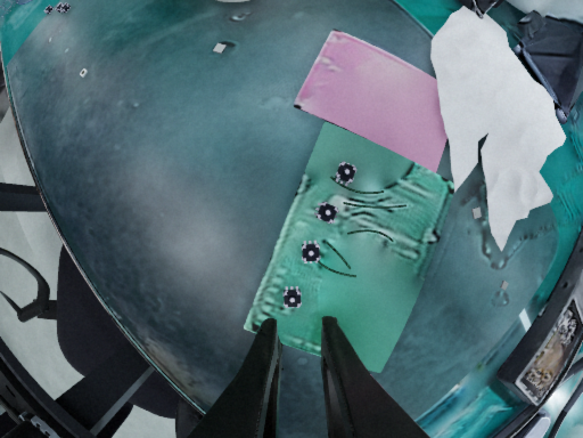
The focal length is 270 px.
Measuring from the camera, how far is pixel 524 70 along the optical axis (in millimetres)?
118

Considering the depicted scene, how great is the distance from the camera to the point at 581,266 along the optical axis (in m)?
0.116

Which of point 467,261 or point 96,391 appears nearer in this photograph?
point 467,261

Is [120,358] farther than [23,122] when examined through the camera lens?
Yes

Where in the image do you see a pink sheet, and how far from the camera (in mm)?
[353, 87], 124 mm

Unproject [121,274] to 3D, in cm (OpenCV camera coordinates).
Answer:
(-9.3, 3.0, 12.7)

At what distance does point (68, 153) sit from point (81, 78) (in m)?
0.053

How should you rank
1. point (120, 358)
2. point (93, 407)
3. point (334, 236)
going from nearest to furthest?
point (334, 236) → point (93, 407) → point (120, 358)

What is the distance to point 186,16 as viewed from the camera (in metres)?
0.126

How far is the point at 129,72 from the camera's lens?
126 millimetres

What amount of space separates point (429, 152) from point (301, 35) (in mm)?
93

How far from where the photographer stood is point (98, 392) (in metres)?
0.192

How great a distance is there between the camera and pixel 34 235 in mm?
957

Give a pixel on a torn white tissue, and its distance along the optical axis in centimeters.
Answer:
[516, 116], 11.3 centimeters

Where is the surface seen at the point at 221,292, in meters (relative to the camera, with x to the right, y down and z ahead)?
(-0.034, 0.036, 0.127)

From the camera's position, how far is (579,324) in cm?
11.9

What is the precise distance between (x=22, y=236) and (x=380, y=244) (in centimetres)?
172.2

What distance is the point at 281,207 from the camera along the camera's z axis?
127 millimetres

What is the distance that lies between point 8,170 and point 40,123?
1.711 m
